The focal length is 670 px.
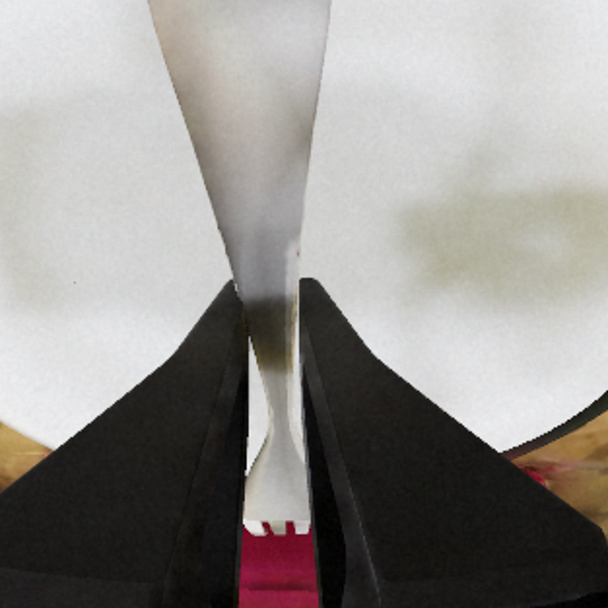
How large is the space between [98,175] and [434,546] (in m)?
0.12

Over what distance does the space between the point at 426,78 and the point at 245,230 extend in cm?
6.4

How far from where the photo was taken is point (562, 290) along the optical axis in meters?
0.18

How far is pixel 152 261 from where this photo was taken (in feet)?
0.55

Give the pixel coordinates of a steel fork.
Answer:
[259, 80]

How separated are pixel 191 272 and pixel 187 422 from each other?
4.19 inches

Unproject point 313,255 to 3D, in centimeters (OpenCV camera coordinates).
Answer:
(0.2, -1.2, 16.7)

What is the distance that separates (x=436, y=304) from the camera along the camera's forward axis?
7.28 inches

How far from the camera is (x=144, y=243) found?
6.41 inches

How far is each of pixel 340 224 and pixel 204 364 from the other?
84mm

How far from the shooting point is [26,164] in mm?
141

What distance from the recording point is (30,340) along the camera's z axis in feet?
0.61

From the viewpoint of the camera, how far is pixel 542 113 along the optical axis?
5.31 inches

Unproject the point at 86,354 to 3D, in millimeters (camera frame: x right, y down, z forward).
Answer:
(-66, 17, 198)

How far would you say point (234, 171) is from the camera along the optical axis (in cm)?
7.6
